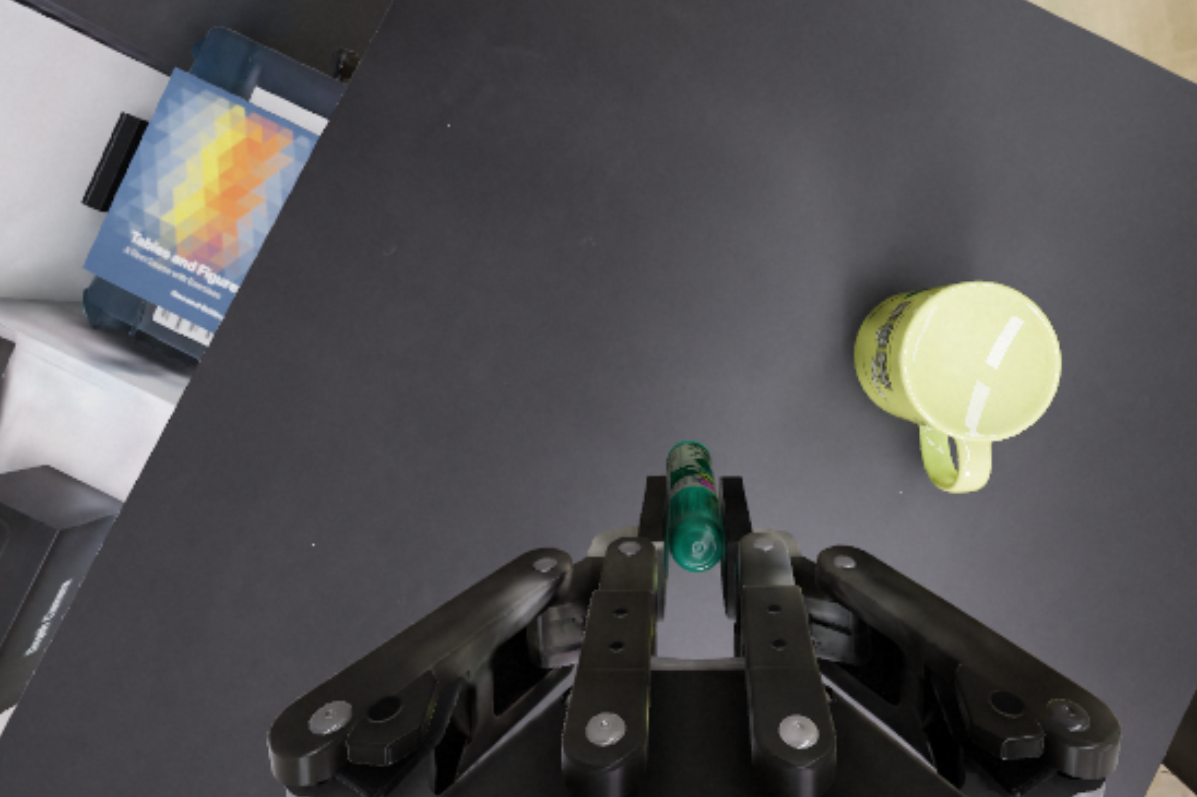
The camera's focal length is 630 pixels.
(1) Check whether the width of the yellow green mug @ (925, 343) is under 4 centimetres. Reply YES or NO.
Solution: NO
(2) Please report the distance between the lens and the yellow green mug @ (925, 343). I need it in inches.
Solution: 13.0
